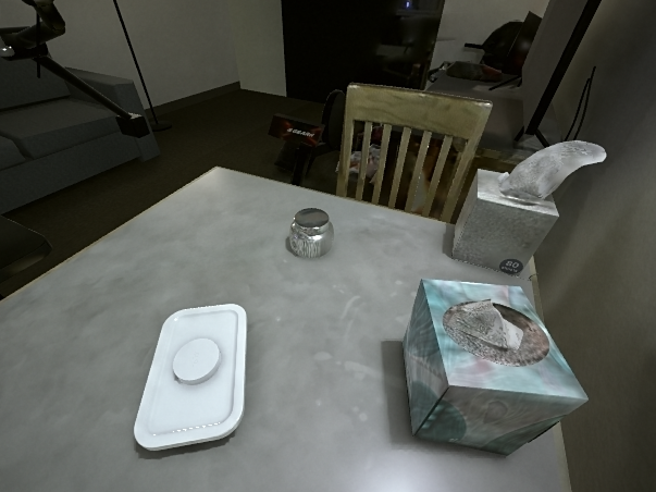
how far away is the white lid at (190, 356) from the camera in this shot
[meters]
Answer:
Around 0.334 m
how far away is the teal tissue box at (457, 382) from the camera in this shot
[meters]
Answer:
Around 0.234 m
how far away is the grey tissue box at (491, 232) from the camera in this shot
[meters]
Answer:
Around 0.470 m
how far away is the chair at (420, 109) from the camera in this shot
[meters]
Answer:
Around 0.876 m
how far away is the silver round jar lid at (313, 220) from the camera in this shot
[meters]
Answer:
Around 0.500 m
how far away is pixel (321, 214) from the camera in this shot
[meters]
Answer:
Around 0.513 m
